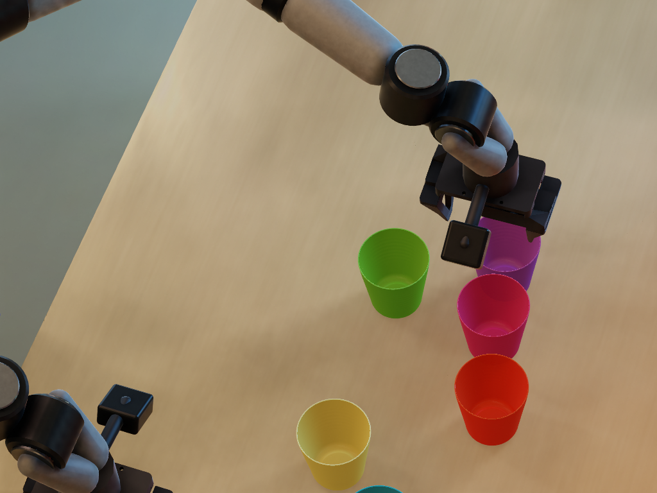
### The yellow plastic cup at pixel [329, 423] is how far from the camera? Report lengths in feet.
8.5

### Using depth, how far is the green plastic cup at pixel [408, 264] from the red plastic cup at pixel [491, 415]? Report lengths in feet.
0.6

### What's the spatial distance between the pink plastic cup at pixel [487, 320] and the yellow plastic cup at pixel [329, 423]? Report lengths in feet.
0.7

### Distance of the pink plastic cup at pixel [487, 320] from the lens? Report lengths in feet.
8.8

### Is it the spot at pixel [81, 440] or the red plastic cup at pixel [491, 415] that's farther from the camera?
red plastic cup at pixel [491, 415]

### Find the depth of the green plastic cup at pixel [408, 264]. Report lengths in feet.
8.9

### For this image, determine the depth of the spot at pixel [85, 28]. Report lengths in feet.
12.7

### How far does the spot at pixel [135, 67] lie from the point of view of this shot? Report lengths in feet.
12.5

